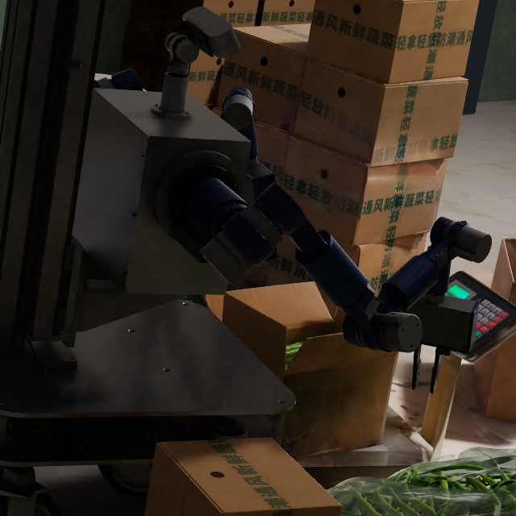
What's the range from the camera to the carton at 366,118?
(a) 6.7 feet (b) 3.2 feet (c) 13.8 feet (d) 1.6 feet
c
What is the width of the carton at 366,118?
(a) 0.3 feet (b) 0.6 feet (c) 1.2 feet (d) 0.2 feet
b
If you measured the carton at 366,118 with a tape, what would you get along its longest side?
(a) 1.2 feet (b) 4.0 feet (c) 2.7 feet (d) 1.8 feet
a
